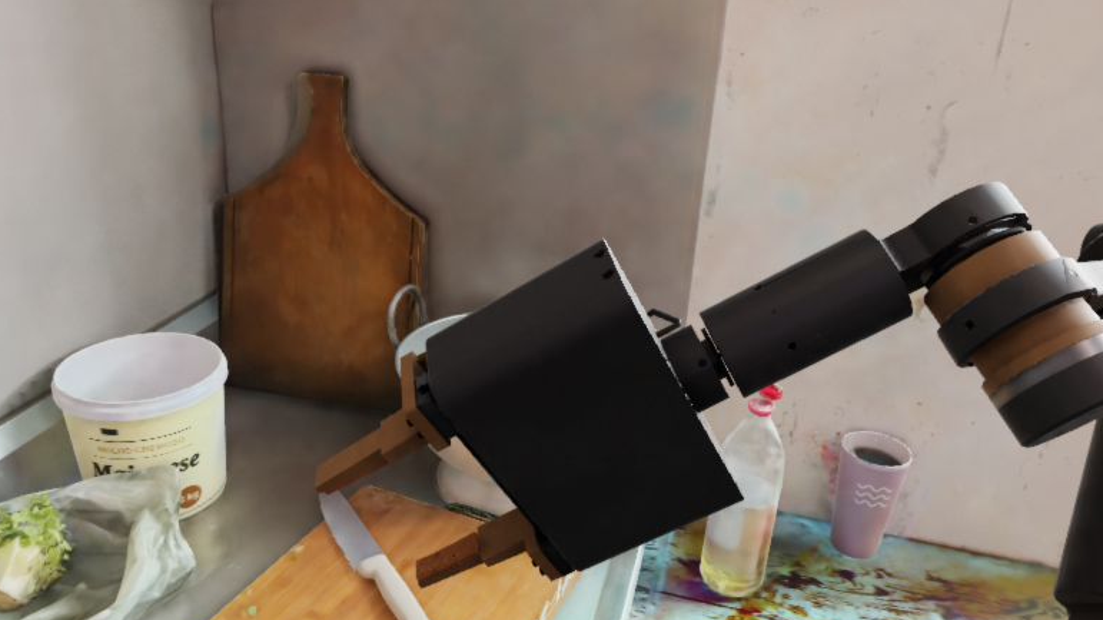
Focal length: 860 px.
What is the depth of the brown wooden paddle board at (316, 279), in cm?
123.1
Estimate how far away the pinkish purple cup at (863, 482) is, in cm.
114.7
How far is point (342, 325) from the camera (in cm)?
123.1
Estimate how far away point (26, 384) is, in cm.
96.8
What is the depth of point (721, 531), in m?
1.013
